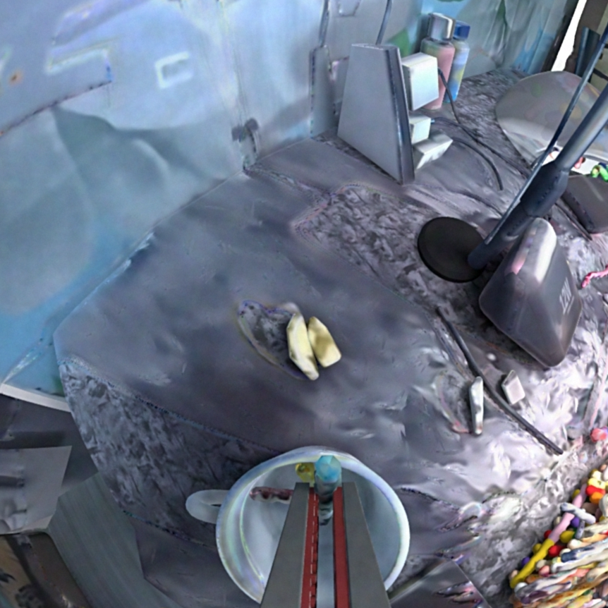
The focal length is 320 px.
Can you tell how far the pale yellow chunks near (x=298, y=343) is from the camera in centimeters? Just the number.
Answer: 20.6
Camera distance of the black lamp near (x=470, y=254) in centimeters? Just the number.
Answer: 22.2
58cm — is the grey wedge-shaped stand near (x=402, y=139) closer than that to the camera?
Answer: Yes.
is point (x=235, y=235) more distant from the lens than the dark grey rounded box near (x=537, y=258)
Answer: Yes.
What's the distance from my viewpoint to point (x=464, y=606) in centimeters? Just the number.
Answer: 12.3
